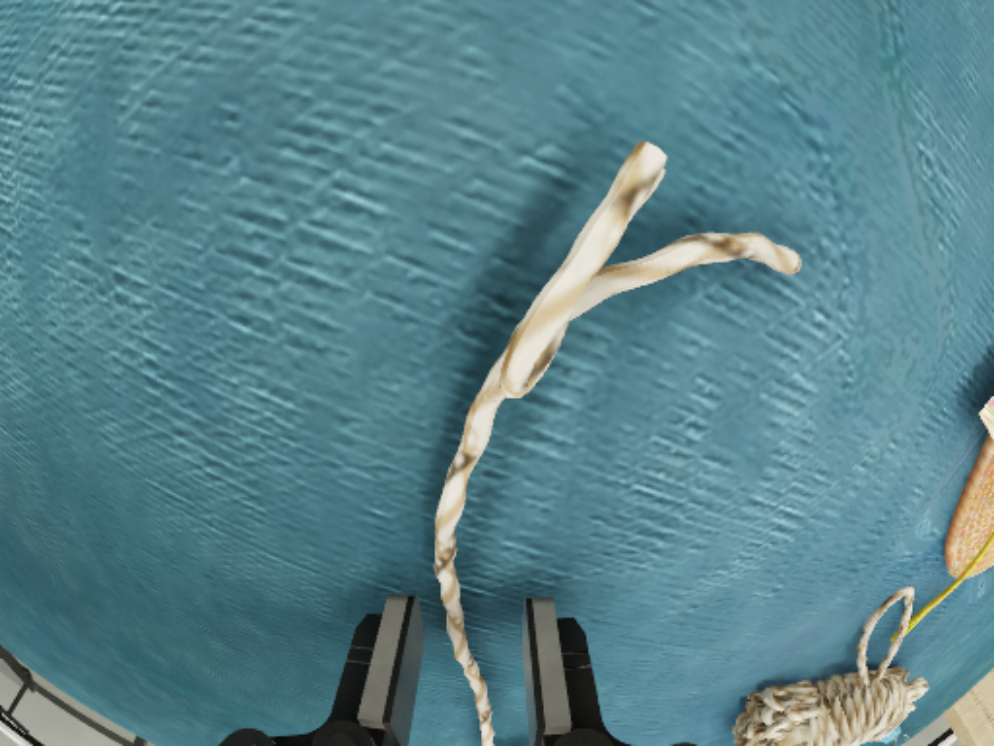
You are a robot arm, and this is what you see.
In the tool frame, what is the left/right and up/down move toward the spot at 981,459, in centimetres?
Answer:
The in-plane displacement from the gripper axis to the spot at 981,459 amounts to 18.3 centimetres to the right and 3.1 centimetres up.
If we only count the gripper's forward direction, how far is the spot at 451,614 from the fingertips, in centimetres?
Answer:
Ignoring sideways offset, the spot at 451,614 is ahead of the fingertips along the gripper's axis by 0.8 centimetres.
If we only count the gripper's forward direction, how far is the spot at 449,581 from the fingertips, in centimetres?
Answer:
Ignoring sideways offset, the spot at 449,581 is ahead of the fingertips along the gripper's axis by 0.5 centimetres.
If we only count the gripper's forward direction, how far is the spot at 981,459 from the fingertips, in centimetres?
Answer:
Ignoring sideways offset, the spot at 981,459 is ahead of the fingertips along the gripper's axis by 1.3 centimetres.
